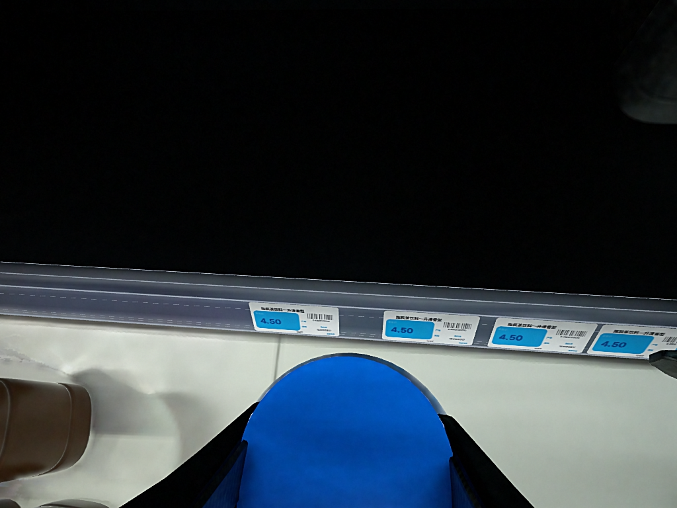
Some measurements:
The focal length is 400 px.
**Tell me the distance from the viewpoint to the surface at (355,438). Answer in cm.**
7.6

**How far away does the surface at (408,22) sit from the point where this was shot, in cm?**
48.0

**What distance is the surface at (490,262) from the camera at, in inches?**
14.3

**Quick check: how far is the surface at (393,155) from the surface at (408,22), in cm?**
19.0

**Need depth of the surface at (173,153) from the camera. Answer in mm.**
434

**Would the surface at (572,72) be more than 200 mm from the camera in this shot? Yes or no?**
Yes

